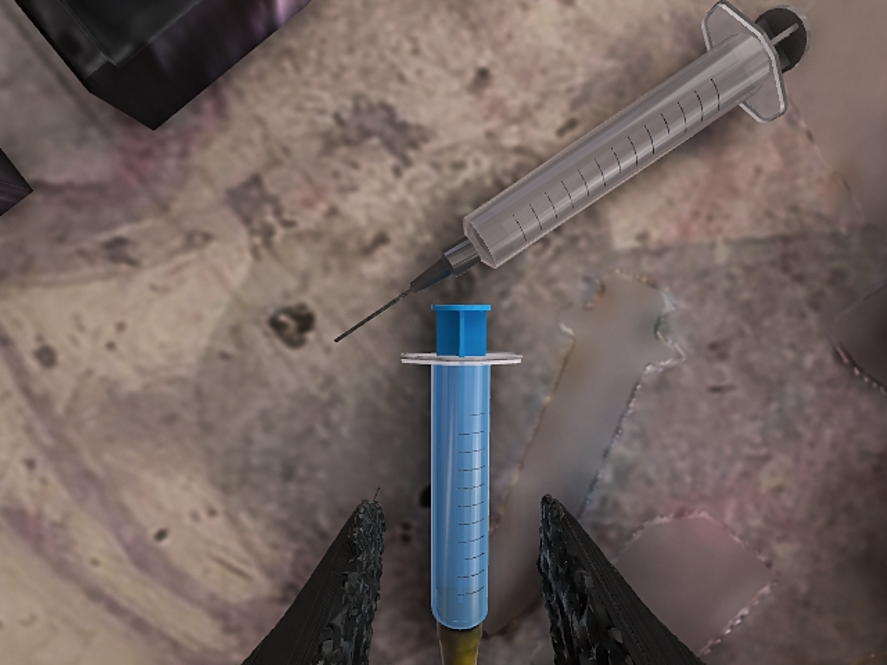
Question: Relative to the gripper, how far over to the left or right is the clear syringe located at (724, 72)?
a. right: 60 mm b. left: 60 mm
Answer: a.

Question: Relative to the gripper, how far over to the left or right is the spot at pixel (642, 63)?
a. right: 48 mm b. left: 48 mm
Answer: a.

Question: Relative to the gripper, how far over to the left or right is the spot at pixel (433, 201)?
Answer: Left: 7 mm.

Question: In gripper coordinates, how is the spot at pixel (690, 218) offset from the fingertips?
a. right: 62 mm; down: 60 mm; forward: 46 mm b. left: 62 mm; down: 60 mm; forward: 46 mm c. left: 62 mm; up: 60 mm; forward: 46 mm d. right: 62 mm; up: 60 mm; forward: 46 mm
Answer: d.

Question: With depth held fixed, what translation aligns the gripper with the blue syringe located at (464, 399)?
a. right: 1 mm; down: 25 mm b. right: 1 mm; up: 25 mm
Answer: b.

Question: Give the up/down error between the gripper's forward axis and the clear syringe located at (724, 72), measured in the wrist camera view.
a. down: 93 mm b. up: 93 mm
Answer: b.

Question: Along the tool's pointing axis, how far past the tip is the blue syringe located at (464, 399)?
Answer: 13 mm.

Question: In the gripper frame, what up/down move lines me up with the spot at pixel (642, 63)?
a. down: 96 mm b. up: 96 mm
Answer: b.

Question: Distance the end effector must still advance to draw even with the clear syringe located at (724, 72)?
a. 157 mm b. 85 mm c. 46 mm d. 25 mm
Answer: c.

